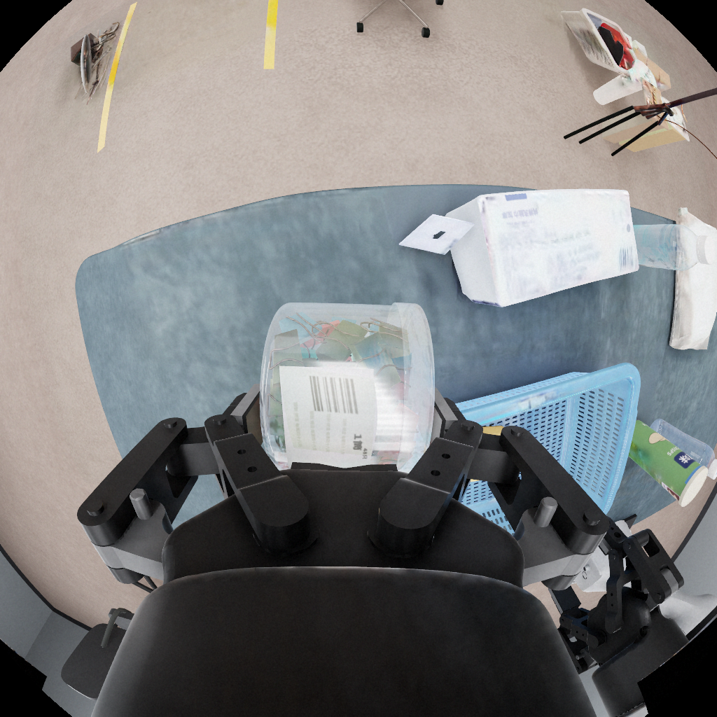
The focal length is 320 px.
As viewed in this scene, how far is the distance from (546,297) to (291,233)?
0.31 meters

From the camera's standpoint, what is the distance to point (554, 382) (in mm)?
331

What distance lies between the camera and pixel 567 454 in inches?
15.82

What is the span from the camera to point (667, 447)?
311 millimetres

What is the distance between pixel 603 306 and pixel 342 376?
16.34 inches

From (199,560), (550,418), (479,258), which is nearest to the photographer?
(199,560)

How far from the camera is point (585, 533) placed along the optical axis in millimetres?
54

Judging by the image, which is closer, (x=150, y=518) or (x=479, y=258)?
(x=150, y=518)

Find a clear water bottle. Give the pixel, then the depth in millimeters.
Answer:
(667,254), 210 millimeters

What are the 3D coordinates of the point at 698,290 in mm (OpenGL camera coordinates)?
(557, 111, -291)

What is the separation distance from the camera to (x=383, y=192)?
0.30 meters

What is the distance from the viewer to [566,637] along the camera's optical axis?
0.532 feet

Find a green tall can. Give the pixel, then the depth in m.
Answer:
[674,463], 0.282 m

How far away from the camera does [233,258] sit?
315 millimetres

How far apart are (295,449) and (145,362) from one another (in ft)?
1.08

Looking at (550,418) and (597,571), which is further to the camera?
(597,571)

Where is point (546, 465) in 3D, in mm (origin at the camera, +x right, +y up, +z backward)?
(59, -34, -83)

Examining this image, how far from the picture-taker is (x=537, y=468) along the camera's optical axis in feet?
0.27

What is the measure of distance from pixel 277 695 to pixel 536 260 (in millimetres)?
297

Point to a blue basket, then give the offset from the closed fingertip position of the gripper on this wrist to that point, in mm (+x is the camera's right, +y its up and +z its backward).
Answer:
(546,393), offset (186, -12, -109)
